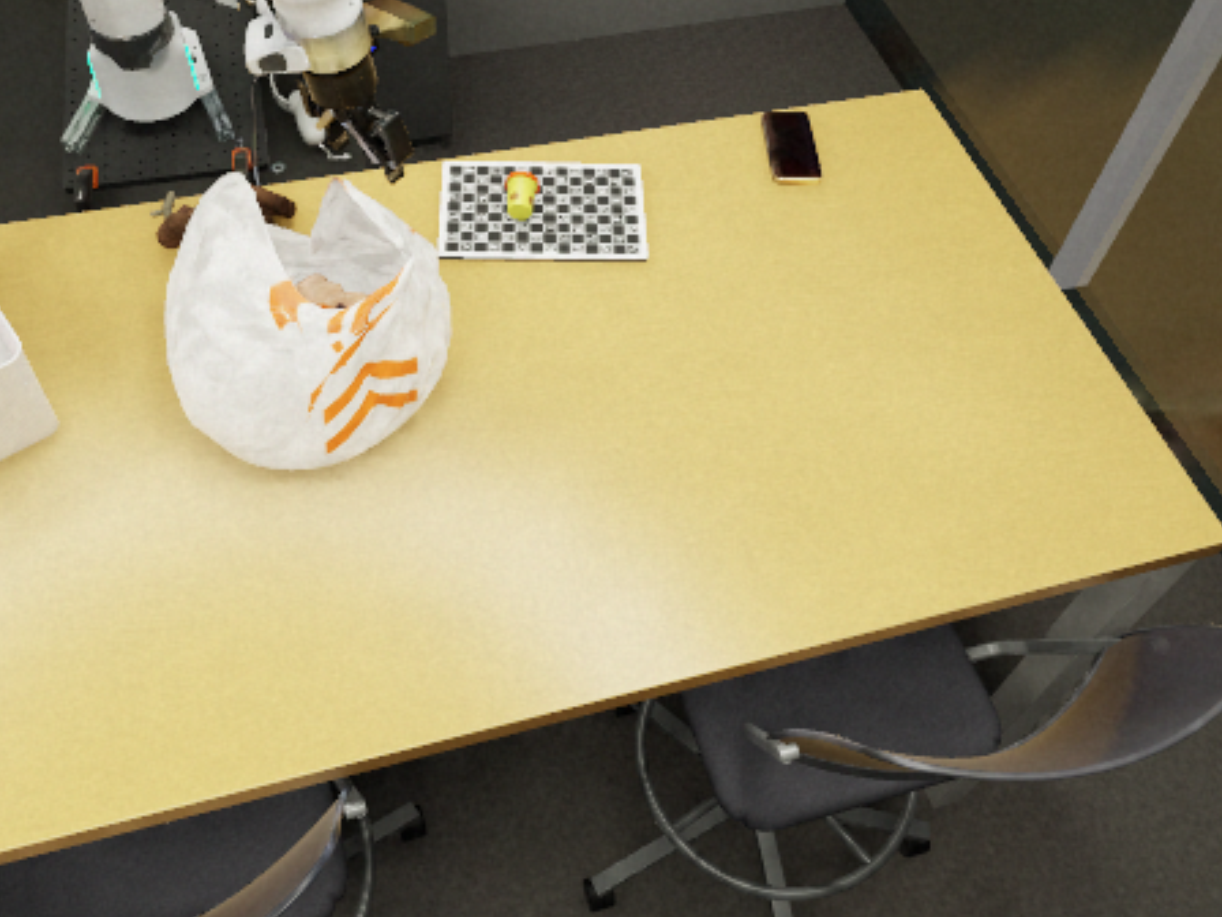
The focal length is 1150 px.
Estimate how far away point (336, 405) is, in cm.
135.5
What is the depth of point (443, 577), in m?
1.355
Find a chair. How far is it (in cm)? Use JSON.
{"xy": [893, 735], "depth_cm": 157.5}
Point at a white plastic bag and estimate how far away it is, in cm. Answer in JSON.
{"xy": [276, 386], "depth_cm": 133.5}
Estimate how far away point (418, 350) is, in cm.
140.5
